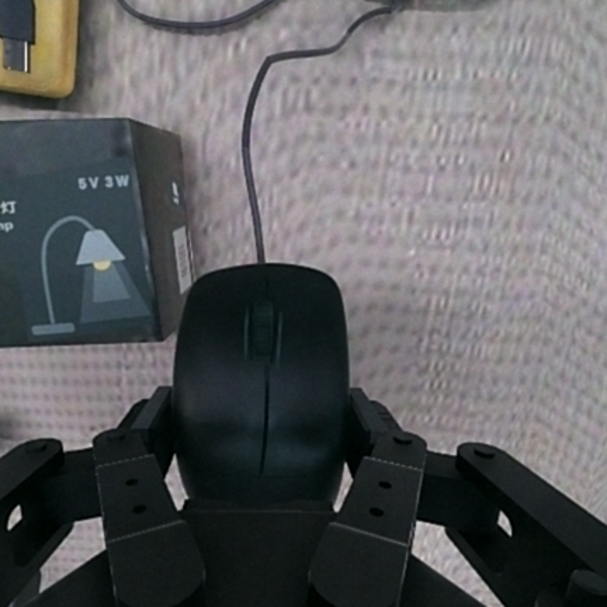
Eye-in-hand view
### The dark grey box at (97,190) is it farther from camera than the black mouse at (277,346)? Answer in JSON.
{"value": true}

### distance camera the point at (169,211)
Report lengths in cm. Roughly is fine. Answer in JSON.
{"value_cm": 22}

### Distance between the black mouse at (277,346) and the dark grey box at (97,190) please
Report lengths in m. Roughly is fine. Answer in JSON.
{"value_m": 0.12}

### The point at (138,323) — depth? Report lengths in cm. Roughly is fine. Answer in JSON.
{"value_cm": 19}

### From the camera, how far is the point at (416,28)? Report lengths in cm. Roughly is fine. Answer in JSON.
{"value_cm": 25}

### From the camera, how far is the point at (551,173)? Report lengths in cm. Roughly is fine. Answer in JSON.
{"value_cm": 27}

